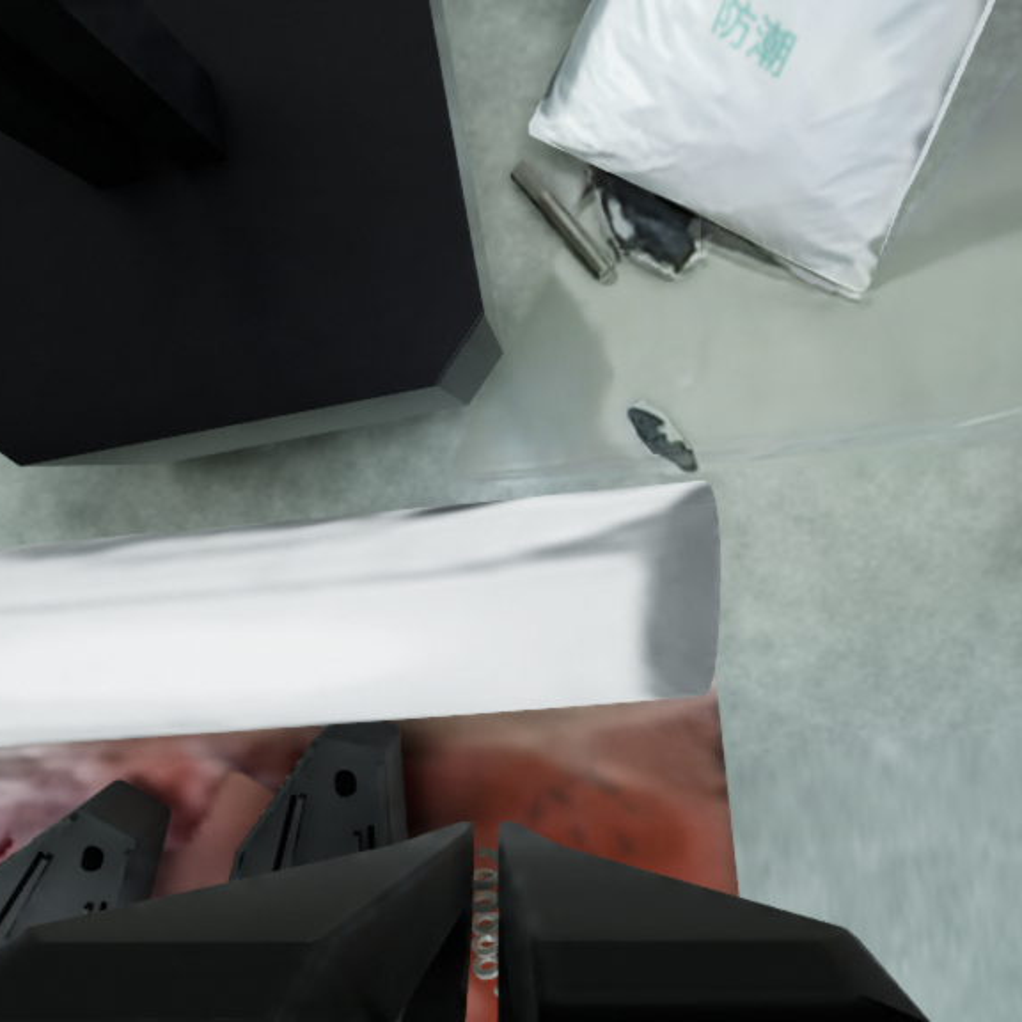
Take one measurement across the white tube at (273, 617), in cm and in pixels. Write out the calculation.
Physical size ≈ 3.8 cm
Edges: (266, 522), (282, 727)
Apparent size = √((282 - 266)² + (727 - 522)²) = 206 px
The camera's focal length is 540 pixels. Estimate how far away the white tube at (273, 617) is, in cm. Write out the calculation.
Distance = focal length · physical size / apparent size = 540 · 3.8 / 206 = 10.0 cm
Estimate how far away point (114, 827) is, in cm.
10.5
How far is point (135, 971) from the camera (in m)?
0.026
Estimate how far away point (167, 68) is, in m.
0.474
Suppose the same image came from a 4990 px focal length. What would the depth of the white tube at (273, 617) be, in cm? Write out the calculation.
Distance = focal length · physical size / apparent size = 4990 · 3.8 / 206 = 92.0 cm
